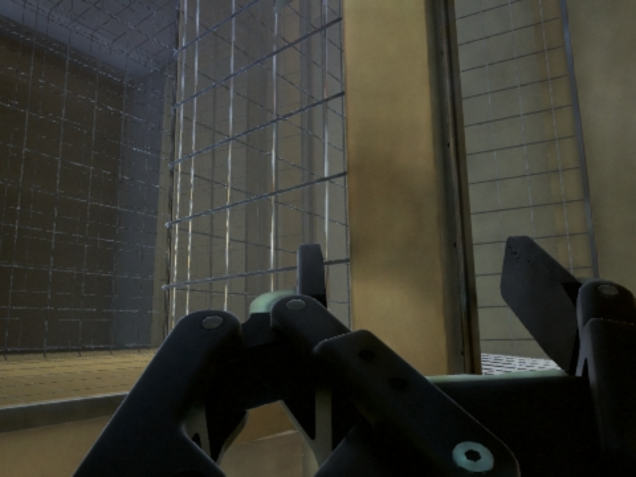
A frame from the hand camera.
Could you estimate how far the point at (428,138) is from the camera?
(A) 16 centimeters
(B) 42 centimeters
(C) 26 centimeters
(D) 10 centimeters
A
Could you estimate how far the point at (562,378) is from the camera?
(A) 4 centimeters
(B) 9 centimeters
B
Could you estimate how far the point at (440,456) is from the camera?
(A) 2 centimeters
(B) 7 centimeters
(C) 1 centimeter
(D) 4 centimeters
B
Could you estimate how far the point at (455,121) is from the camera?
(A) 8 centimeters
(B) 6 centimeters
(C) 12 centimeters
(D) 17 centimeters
D
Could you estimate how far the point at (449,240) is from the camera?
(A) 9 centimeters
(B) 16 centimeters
B
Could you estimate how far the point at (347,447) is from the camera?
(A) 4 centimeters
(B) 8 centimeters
B
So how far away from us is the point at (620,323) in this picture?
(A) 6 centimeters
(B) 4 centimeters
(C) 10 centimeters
C
